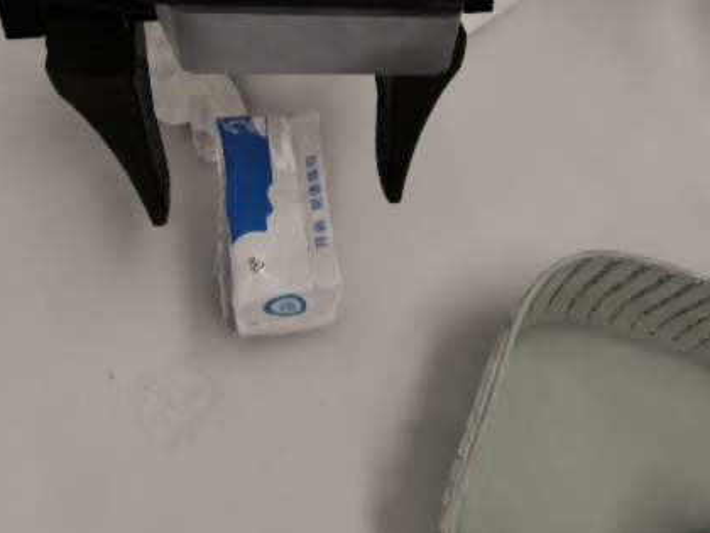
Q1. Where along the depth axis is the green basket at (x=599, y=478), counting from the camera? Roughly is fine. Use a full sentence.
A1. The z-distance from the camera to the green basket at (x=599, y=478) is 17 inches.

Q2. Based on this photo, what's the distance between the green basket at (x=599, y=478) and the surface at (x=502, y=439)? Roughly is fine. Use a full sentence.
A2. The surface at (x=502, y=439) lies at a distance from the green basket at (x=599, y=478) of about 2 inches.

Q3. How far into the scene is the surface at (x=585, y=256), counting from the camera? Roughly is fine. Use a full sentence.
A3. The distance from the camera to the surface at (x=585, y=256) is 14 inches.

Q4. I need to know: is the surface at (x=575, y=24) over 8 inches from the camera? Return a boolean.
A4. true

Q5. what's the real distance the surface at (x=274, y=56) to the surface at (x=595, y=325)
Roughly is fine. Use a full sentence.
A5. Measured in 3D, the distance from the surface at (x=274, y=56) to the surface at (x=595, y=325) is 10 inches.

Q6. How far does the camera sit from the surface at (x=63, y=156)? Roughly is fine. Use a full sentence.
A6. The distance from the camera to the surface at (x=63, y=156) comes out to 17 inches.

